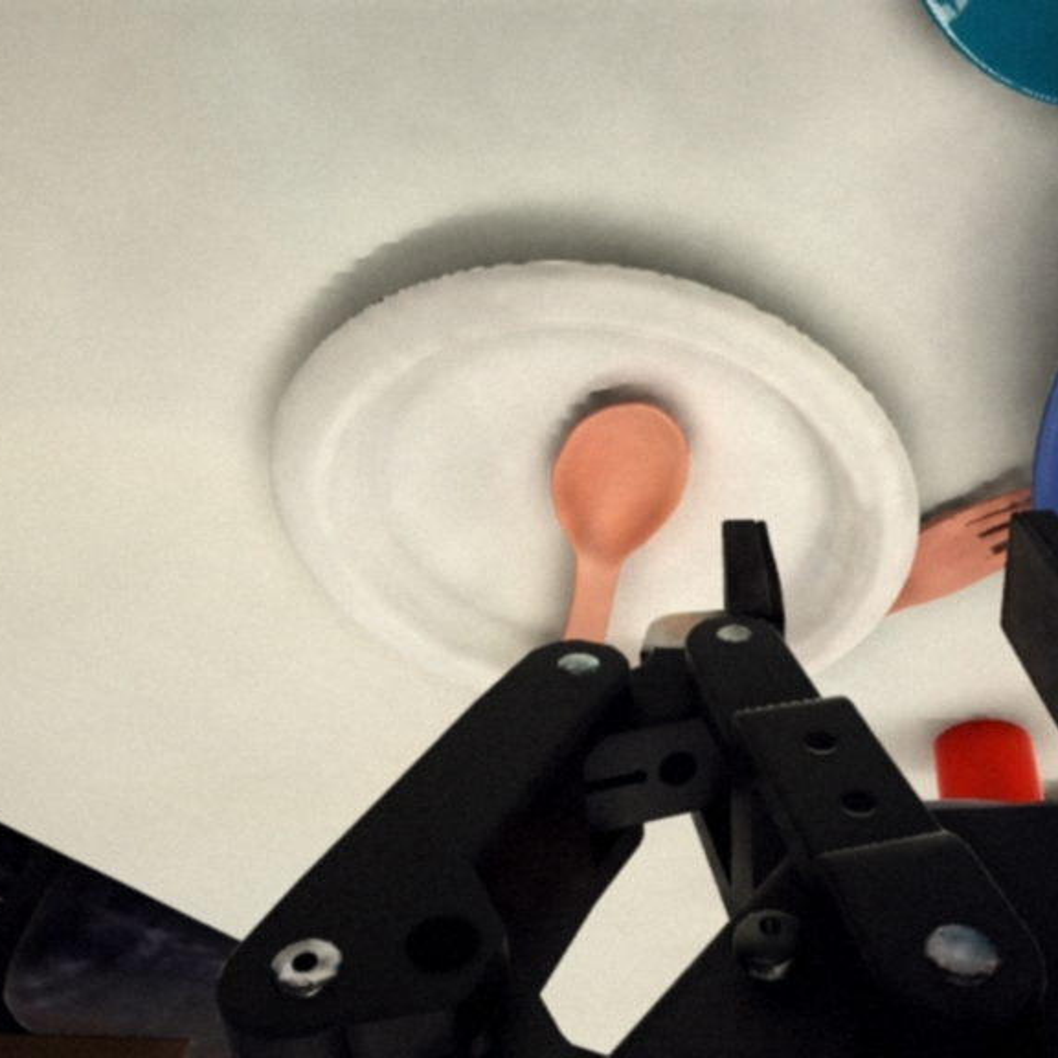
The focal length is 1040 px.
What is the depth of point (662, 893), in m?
0.497
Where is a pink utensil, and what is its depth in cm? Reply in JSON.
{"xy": [630, 498], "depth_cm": 29.1}
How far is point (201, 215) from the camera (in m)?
0.240
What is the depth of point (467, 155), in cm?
22.5
